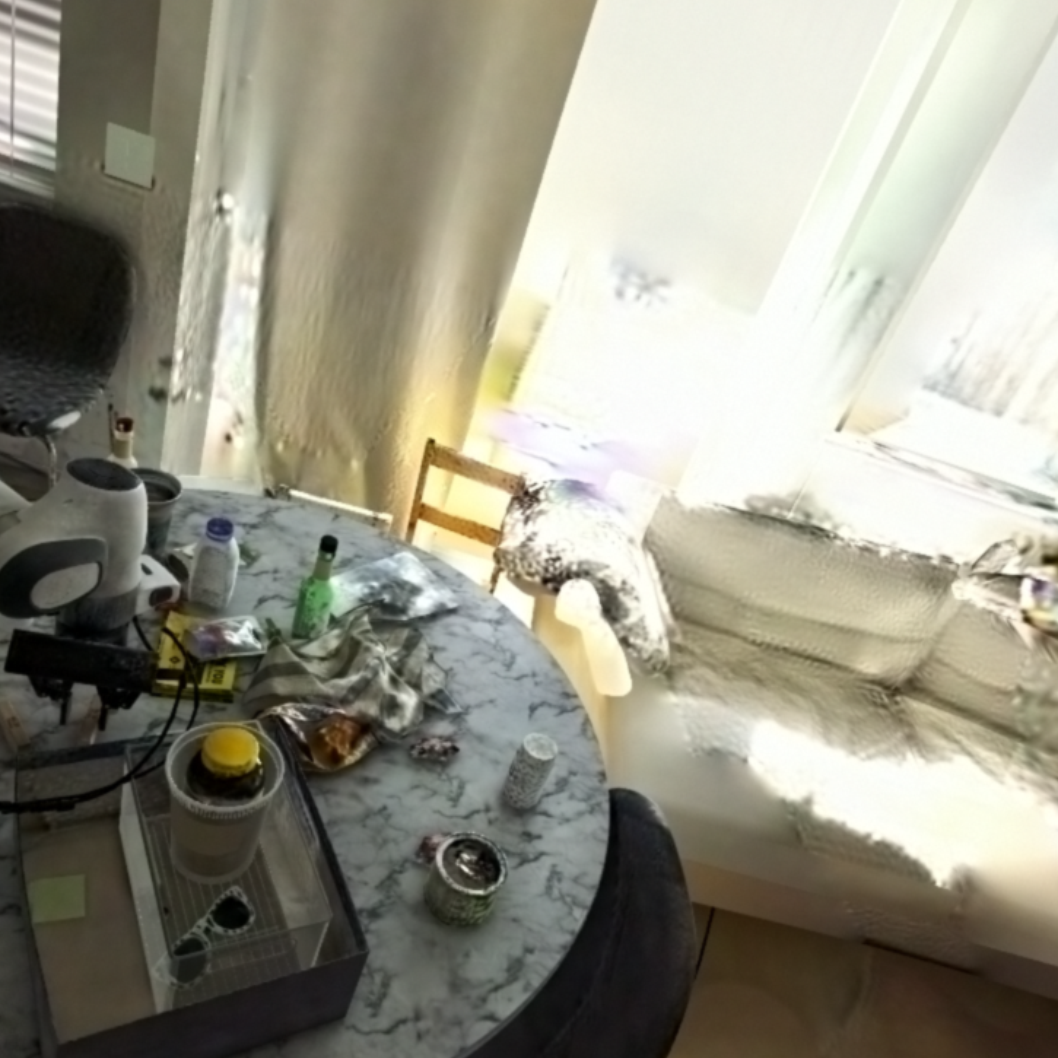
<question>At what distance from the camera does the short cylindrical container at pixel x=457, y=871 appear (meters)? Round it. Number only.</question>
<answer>1.1</answer>
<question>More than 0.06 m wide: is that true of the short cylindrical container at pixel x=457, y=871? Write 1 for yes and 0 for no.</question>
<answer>1</answer>
